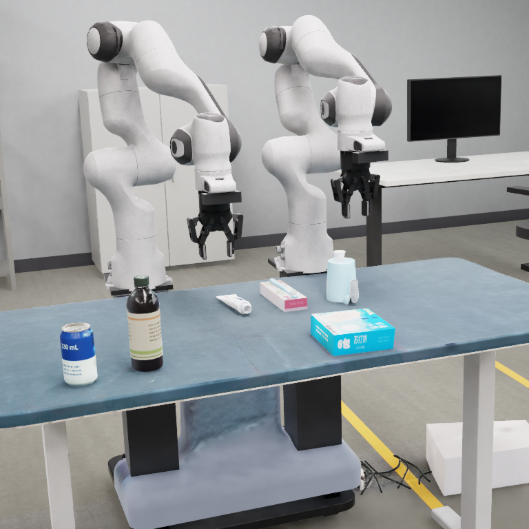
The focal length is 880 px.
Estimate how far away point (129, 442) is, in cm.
248.8
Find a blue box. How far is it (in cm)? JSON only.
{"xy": [377, 336], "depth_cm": 186.0}
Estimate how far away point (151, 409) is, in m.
2.485
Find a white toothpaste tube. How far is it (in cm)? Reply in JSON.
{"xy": [244, 307], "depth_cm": 216.4}
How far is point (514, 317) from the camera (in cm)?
207.2
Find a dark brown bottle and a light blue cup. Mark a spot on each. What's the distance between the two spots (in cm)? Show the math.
Dark brown bottle: at (142, 334), depth ≈ 176.8 cm
Light blue cup: at (342, 285), depth ≈ 223.0 cm
Offset across the image ≈ 45.1 cm
Depth offset = 223.0 - 176.8 = 46.2 cm
Distance = sqrt(offset across the image^2 + depth offset^2) = sqrt(45.1^2 + 46.2^2) = 64.6 cm
